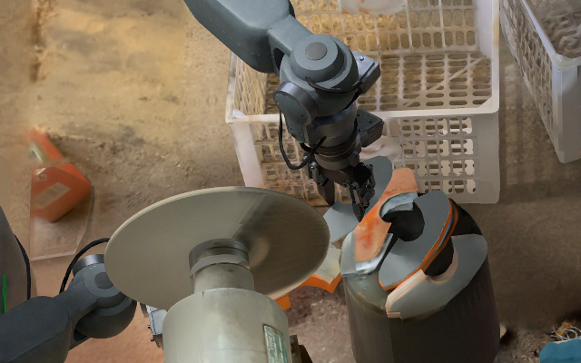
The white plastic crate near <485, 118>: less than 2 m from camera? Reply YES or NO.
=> NO
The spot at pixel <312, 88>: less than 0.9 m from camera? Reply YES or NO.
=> NO
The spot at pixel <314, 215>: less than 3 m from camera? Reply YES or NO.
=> YES
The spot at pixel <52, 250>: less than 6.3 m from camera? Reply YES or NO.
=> YES
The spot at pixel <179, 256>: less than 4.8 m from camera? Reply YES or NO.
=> YES
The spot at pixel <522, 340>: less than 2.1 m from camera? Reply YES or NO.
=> NO
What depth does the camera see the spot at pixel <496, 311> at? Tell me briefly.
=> 2.69 m, roughly.
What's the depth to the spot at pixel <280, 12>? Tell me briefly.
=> I'd say 2.30 m.
